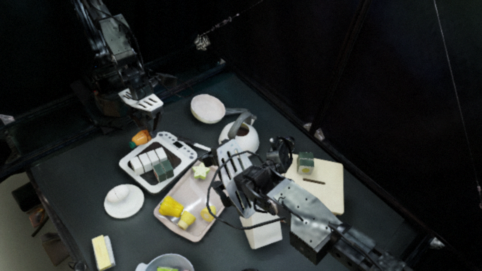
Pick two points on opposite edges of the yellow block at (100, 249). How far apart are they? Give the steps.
Real size ≈ 7.8 cm
Edge pixels: (97, 237), (105, 268)
Size in the image = √((105 - 97)² + (268 - 237)²) = 32 px
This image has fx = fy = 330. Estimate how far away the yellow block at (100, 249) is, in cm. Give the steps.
Depth = focal length × real size / size in the image = 330 × 7.8 / 32 = 80.4 cm
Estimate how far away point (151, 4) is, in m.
1.064
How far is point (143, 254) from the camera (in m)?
0.791
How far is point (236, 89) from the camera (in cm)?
118.7
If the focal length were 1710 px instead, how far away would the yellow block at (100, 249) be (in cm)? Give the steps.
Depth = focal length × real size / size in the image = 1710 × 7.8 / 32 = 416.8 cm
